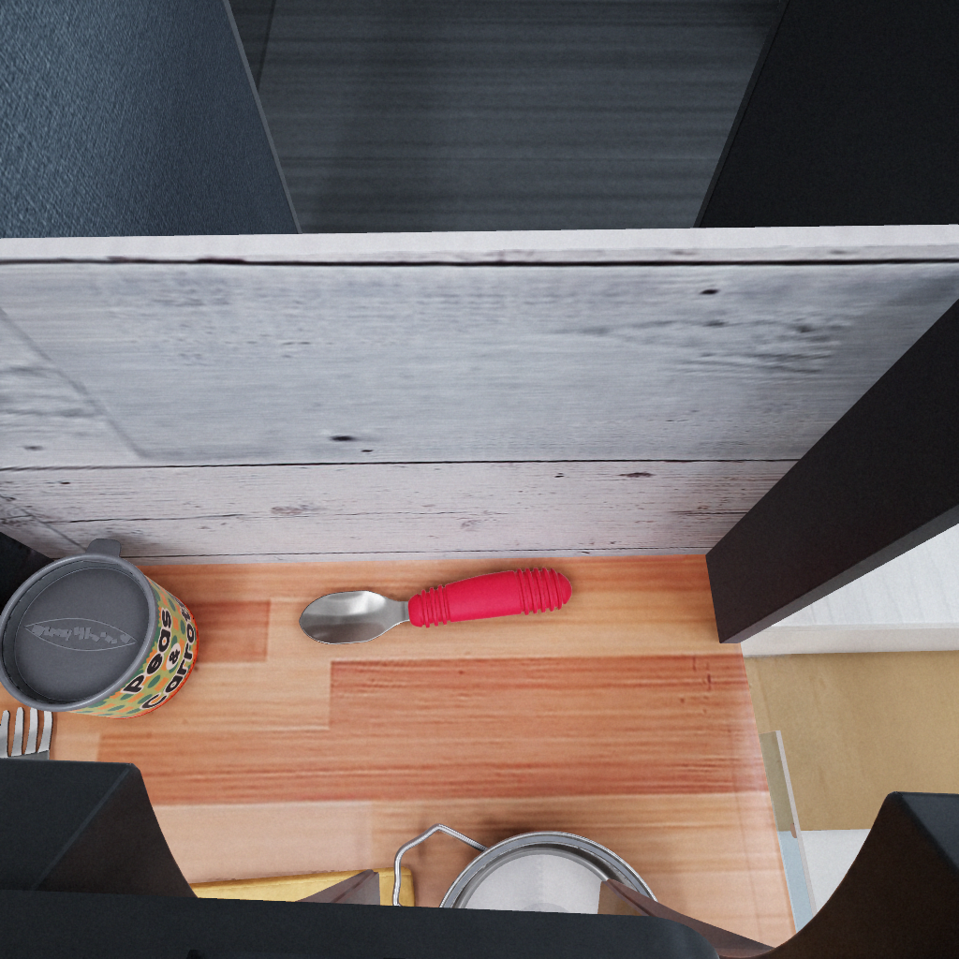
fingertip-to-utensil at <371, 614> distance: 22.0 centimetres
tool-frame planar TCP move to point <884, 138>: 16.1 centimetres to the right / 17.0 centimetres up
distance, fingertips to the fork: 28.6 centimetres
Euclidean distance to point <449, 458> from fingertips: 14.8 centimetres
